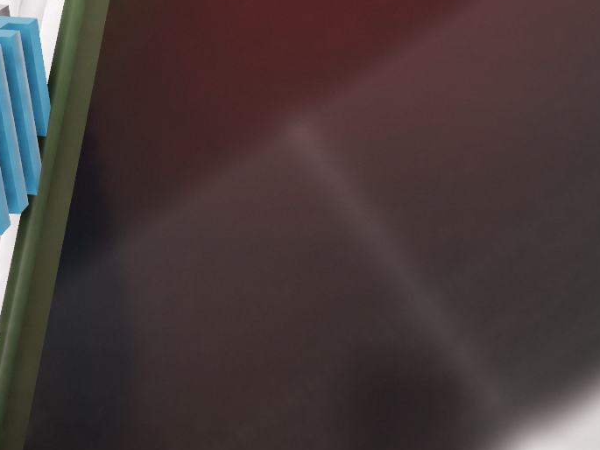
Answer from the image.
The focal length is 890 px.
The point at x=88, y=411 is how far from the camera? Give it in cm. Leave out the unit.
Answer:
8.5
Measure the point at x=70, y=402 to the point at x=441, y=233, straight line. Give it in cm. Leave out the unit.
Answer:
3.9
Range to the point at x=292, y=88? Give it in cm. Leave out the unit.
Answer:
8.9
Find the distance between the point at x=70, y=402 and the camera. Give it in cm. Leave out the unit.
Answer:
8.5
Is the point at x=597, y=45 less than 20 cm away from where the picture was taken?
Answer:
yes
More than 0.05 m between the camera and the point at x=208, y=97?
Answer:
yes
